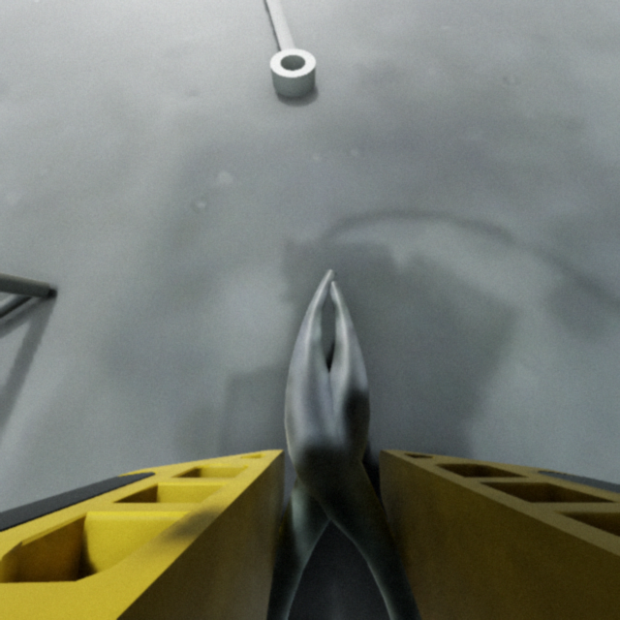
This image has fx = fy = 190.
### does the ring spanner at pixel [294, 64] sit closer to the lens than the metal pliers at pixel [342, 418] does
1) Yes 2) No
2

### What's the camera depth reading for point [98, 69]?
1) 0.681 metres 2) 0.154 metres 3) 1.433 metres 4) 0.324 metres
2

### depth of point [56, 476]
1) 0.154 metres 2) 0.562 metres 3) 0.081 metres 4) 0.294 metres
3

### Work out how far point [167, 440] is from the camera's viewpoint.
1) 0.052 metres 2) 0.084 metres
2

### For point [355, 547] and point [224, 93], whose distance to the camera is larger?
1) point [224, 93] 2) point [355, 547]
1

